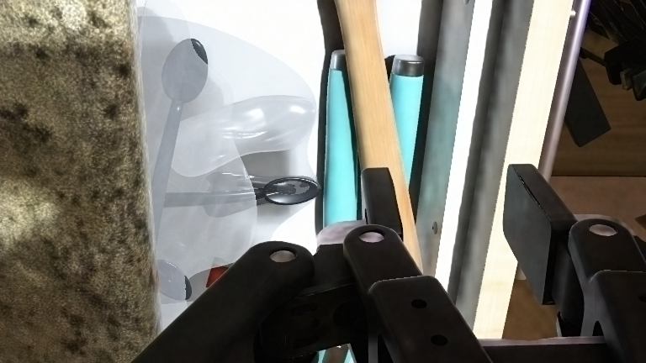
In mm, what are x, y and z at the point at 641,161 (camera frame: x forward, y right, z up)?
(1236, 652, 40)

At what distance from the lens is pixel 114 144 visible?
0.779ft

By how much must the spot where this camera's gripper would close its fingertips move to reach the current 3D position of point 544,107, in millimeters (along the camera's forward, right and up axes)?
(121, 72, 40)

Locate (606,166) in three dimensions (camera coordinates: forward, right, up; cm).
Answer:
(123.4, 58.0, 3.0)

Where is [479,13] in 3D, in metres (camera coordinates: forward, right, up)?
(0.299, 0.077, 0.084)

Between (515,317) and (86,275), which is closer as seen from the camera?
(86,275)

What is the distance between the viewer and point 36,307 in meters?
0.264

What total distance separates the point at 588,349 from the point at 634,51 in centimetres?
41.0

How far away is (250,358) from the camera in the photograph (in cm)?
10.4

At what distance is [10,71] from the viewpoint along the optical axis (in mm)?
220

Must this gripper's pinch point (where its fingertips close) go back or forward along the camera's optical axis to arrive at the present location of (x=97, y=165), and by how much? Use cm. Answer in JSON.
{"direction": "forward", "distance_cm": 6.9}

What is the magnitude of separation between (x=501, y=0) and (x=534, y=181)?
0.576 ft

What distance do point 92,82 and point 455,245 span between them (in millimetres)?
224

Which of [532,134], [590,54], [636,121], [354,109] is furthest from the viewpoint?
[636,121]

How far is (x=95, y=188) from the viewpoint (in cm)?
24.3

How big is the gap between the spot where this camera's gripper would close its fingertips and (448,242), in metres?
0.192

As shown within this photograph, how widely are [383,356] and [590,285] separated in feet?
0.125

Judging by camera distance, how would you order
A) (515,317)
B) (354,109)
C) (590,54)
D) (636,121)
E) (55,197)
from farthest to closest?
1. (636,121)
2. (590,54)
3. (515,317)
4. (354,109)
5. (55,197)

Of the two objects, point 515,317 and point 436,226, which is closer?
point 436,226

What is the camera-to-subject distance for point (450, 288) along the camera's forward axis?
1.214ft

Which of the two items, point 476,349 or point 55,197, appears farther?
point 55,197

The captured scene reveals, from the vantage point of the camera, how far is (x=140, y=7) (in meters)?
0.332

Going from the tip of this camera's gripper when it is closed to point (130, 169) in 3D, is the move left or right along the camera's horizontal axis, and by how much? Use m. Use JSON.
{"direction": "left", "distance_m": 0.113}

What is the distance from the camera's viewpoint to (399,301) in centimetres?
9.5

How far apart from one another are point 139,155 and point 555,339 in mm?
193

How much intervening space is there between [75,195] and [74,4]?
2.98 inches

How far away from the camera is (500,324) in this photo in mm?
346
